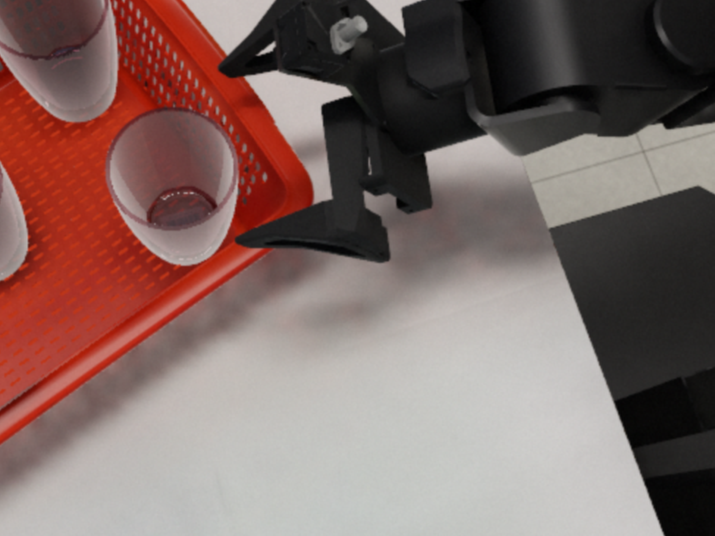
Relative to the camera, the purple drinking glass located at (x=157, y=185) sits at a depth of 67.3 centimetres.
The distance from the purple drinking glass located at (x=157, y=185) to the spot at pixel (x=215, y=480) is 20.0 centimetres.
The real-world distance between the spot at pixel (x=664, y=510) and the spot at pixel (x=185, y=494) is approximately 53.5 centimetres.
